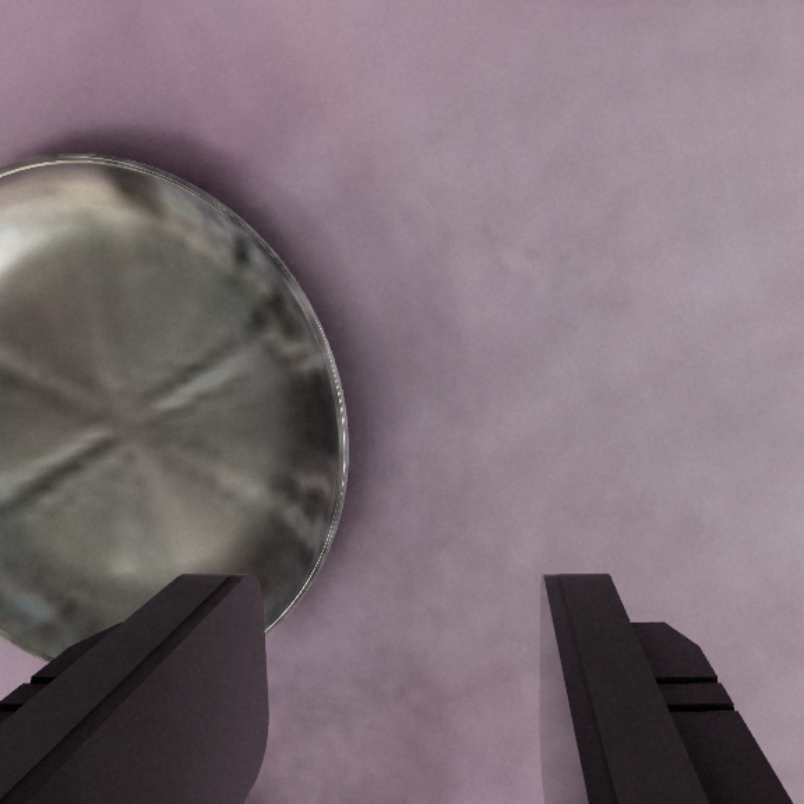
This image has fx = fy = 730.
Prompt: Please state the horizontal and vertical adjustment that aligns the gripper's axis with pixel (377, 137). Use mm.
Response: Left by 21 millimeters, then up by 77 millimeters.

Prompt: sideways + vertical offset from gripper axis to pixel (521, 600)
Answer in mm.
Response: Right by 15 millimeters, then down by 43 millimeters.

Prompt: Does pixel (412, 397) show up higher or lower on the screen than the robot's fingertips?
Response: Higher.

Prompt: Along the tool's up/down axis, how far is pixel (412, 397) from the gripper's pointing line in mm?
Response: Up by 12 millimeters.

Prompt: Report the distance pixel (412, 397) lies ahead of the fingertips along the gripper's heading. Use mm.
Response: 123 millimeters.

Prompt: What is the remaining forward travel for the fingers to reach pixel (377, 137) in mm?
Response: 124 millimeters.

